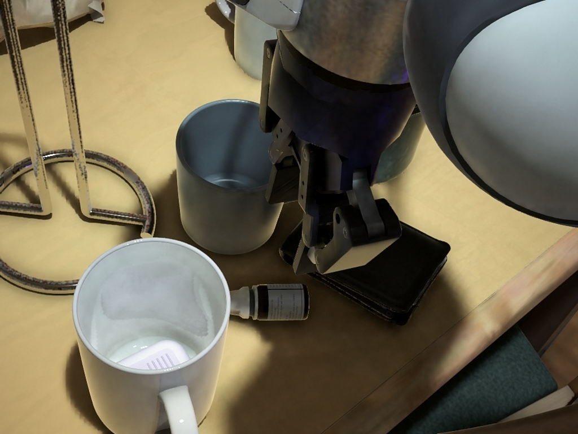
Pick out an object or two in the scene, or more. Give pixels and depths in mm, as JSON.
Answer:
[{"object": "flat black case", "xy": [393, 282], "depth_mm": 603}, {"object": "small bottle", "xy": [273, 295], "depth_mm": 592}, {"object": "large white mug", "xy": [179, 309], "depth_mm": 547}, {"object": "metal paper towel holder", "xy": [65, 61], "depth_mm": 504}]

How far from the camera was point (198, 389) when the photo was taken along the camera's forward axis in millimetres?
486

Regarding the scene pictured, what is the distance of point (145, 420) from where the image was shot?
0.495 metres

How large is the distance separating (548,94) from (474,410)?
80.3cm

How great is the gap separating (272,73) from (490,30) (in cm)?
20.2

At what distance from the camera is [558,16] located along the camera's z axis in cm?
18.6

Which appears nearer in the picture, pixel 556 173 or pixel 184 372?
pixel 556 173

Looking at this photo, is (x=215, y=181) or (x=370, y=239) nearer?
(x=370, y=239)

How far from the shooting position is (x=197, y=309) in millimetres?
534

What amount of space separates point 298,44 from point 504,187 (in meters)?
0.147

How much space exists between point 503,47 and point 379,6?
4.78 inches

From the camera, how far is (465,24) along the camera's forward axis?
20.1cm

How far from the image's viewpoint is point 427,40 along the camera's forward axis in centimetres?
21.7

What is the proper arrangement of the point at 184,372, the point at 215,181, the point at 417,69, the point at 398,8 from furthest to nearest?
the point at 215,181
the point at 184,372
the point at 398,8
the point at 417,69

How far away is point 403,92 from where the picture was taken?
0.366 m

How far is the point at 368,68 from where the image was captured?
1.098 feet

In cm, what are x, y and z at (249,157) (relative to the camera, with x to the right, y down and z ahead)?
(-3.2, -4.7, 65.7)

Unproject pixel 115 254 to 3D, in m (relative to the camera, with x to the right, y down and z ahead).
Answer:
(-0.103, 0.022, 0.488)
